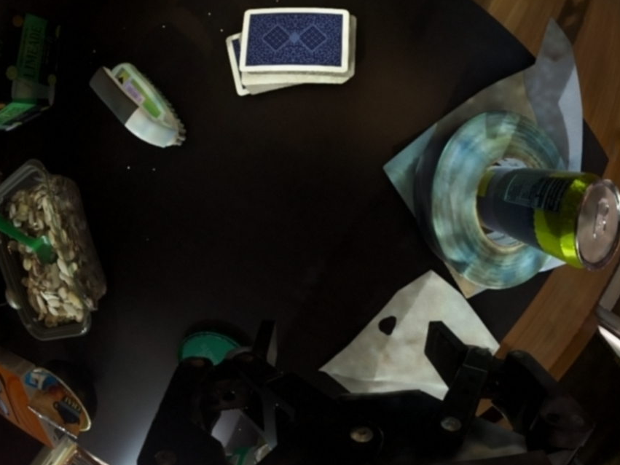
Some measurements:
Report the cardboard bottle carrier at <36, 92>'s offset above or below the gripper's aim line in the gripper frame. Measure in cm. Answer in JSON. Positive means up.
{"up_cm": 21.5}
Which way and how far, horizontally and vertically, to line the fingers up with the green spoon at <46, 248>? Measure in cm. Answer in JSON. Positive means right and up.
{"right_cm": -31.9, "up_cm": 3.9}
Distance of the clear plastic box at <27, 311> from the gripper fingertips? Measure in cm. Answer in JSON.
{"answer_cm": 37.2}
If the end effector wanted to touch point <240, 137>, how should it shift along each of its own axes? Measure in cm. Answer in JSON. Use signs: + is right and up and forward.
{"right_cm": -8.5, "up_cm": 12.9, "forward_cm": 10.1}
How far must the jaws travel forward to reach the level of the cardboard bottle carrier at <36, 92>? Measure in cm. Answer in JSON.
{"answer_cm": 6.3}
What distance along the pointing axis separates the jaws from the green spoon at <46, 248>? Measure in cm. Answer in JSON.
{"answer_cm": 7.9}
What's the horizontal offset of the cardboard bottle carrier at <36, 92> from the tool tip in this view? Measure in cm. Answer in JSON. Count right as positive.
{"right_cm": -31.9}
